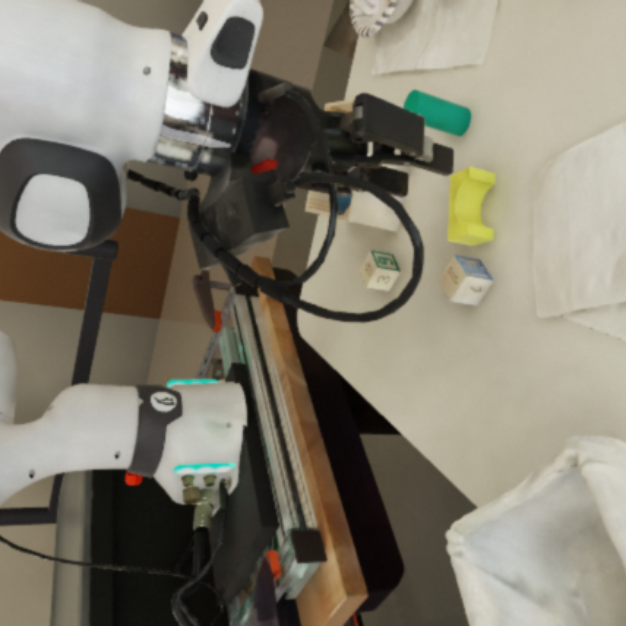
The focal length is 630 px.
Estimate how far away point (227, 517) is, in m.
0.872
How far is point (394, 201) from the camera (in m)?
0.322
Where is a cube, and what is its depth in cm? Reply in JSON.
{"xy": [383, 269], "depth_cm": 67.0}
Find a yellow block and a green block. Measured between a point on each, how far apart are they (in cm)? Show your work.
Yellow block: pixel (467, 189), depth: about 55.4 cm
Green block: pixel (433, 107), depth: about 57.7 cm
Gap in the image plane: about 8.5 cm
Depth gap = 57.7 - 55.4 = 2.3 cm
Distance = sqrt(gap in the image plane^2 + depth gap^2) = sqrt(8.5^2 + 2.3^2) = 8.8 cm
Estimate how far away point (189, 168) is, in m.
0.435
